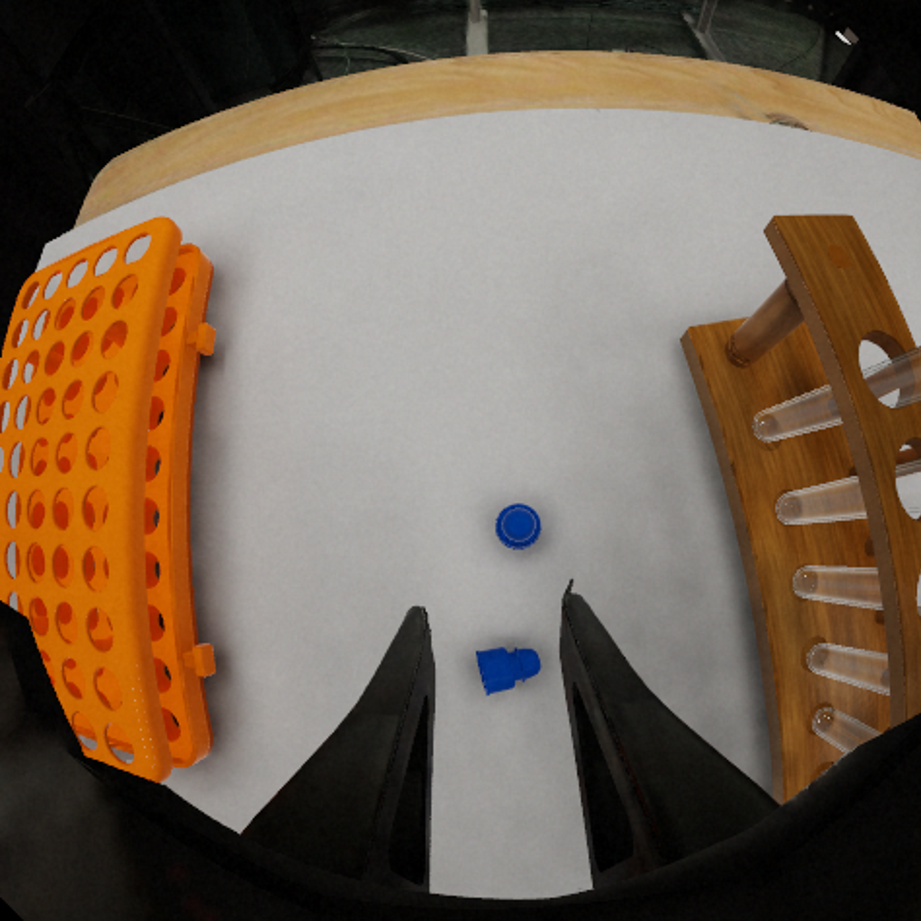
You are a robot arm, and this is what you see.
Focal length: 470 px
The distance from the camera to the point at (x=601, y=183) is 205 mm.
Laterally, the point at (x=601, y=183) lies away from the gripper tips by 57 mm right.
Laterally, the point at (x=405, y=597) lies away from the gripper tips by 31 mm left.
I need to move sideways to line up with the point at (x=90, y=543), and the move is 147 mm left.
The gripper's vertical error to the point at (x=601, y=183), expressed in its own frame, is 84 mm up.
